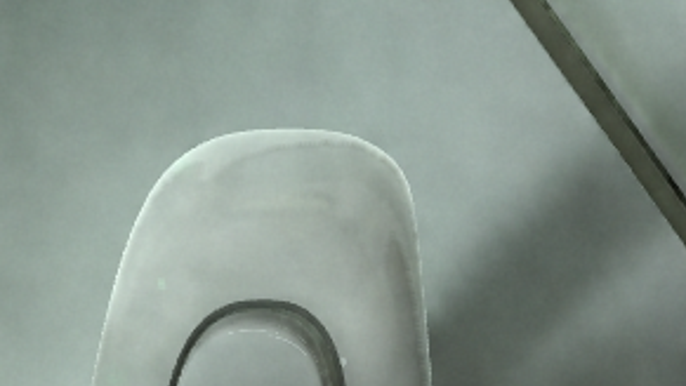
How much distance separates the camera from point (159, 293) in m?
0.145

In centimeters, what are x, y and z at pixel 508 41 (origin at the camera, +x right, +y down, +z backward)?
(4.2, -3.8, -36.9)

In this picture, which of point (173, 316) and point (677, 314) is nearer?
point (173, 316)

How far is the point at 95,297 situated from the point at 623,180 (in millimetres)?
134

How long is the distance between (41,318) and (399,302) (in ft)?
0.762

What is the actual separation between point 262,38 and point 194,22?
18mm

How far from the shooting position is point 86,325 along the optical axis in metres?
0.362

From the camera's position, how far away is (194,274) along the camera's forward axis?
14.5cm

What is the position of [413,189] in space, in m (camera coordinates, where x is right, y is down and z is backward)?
(0.018, -0.001, -0.365)

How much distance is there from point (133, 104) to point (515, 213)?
99mm

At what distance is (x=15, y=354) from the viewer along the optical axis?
361 millimetres

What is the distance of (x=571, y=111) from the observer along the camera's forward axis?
36.6 cm

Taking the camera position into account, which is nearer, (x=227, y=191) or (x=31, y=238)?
(x=227, y=191)

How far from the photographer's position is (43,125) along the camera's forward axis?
1.210 feet

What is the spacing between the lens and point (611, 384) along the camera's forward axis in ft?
1.171

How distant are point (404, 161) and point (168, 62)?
6.5 centimetres

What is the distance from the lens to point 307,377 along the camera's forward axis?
0.135 metres

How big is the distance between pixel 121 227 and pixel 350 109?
64mm

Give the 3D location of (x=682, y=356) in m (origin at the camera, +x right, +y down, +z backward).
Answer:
(0.083, 0.040, -0.358)

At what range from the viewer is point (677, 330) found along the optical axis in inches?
14.11
